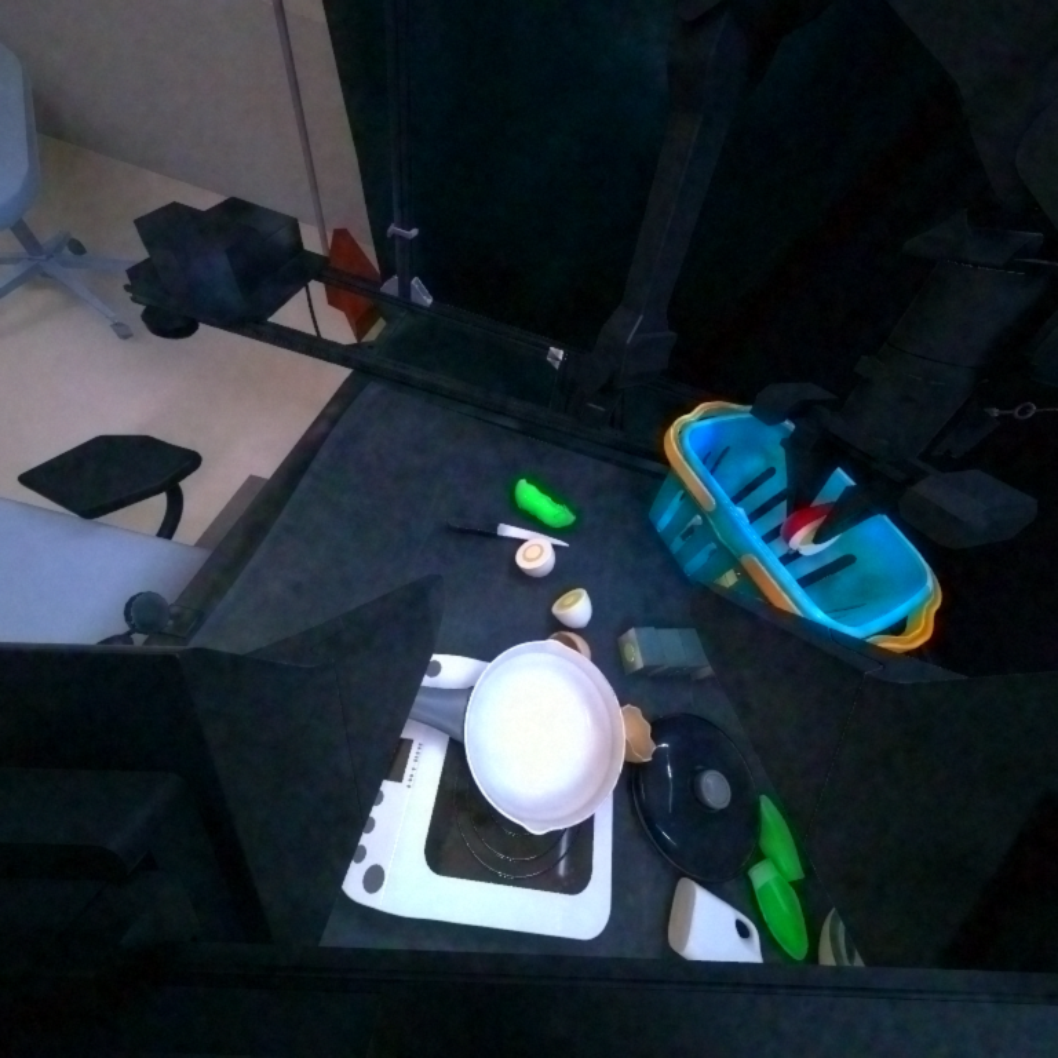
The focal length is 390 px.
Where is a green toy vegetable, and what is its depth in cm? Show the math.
Pixel: (526, 491)
Edges: (515, 488), (569, 524)
Apparent span = √((569 − 515)² + (524 − 488)²) = 65 px
Physical span ≈ 7.3 cm
Depth = focal length × physical span / apparent span = 390 × 7.3 / 65 = 43.8 cm
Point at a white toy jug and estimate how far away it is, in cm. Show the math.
Pixel: (693, 922)
Edges: (669, 918), (752, 921)
Apparent span = √((752 − 669)² + (921 − 918)²) = 83 px
Physical span ≈ 6.0 cm
Depth = focal length × physical span / apparent span = 390 × 6.0 / 83 = 28.2 cm
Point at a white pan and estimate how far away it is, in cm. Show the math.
Pixel: (547, 758)
Edges: (475, 780), (594, 665)
Apparent span = √((594 − 475)² + (780 − 665)²) = 165 px
Physical span ≈ 11.6 cm
Depth = focal length × physical span / apparent span = 390 × 11.6 / 165 = 27.4 cm
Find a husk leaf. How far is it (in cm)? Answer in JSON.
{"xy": [788, 868], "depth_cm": 31.0}
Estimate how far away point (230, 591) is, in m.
0.331
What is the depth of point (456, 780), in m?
0.270
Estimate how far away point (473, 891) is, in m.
0.242
